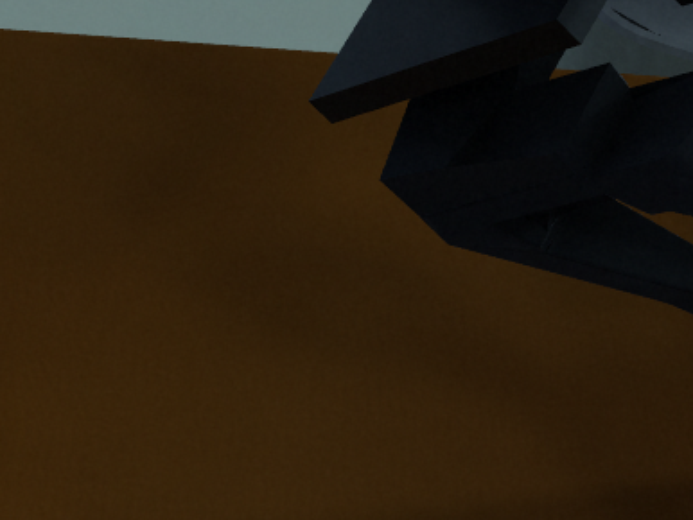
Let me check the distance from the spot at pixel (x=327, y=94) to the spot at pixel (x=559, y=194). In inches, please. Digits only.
1.7
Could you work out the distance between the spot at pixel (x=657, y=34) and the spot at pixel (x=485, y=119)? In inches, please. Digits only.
34.8
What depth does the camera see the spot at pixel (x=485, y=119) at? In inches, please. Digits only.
21.8
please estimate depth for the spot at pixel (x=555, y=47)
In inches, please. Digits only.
20.2
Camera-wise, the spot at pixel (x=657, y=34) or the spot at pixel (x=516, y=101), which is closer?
spot at pixel (x=516, y=101)
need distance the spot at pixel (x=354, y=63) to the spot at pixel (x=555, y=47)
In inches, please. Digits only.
2.1
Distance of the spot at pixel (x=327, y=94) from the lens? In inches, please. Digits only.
21.8
